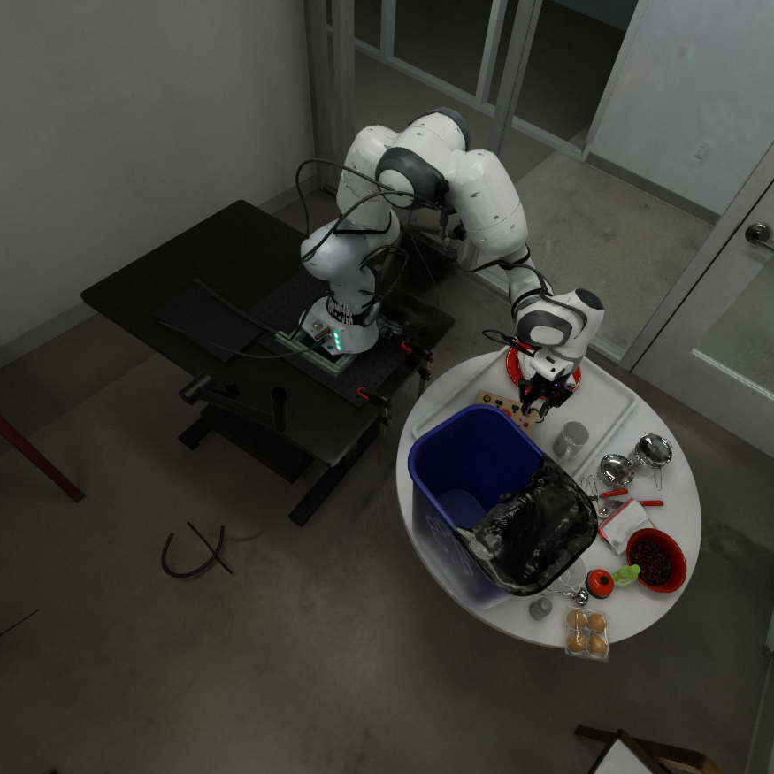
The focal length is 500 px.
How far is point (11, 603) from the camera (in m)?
1.686
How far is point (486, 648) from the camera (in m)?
1.828
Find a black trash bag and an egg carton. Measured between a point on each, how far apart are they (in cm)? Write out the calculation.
Black trash bag: at (551, 539), depth ~ 98.6 cm
Egg carton: at (593, 622), depth ~ 117.3 cm
Difference across the image ~ 29.2 cm
Depth difference = 117.3 - 98.6 = 18.7 cm
Total distance = sqrt(difference across the image**2 + depth difference**2) = sqrt(29.2**2 + 18.7**2) = 34.7 cm
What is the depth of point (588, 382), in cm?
168.2
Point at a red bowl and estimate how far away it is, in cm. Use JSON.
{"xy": [662, 548], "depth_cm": 135.5}
